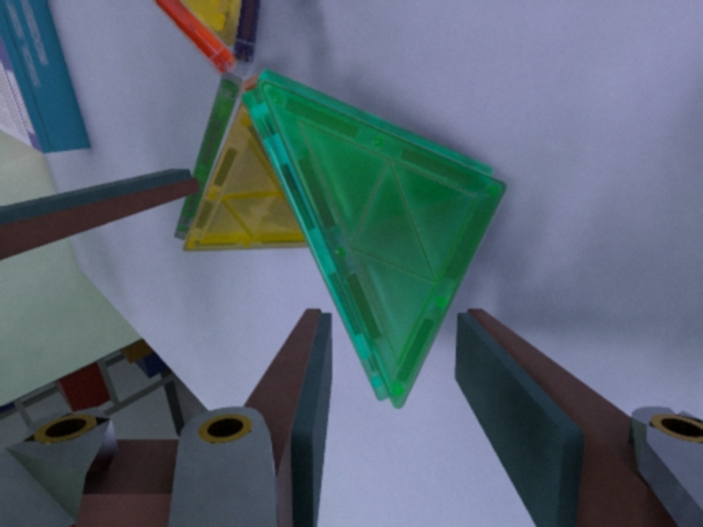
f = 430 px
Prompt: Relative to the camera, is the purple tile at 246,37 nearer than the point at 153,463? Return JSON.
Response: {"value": false}

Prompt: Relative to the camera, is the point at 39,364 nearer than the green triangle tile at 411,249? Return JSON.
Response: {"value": false}

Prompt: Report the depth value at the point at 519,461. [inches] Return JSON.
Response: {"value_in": 2.9}

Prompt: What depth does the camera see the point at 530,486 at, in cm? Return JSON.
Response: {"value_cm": 6.9}

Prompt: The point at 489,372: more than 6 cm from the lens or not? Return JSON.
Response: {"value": true}

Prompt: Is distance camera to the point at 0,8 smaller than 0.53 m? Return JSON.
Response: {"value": true}

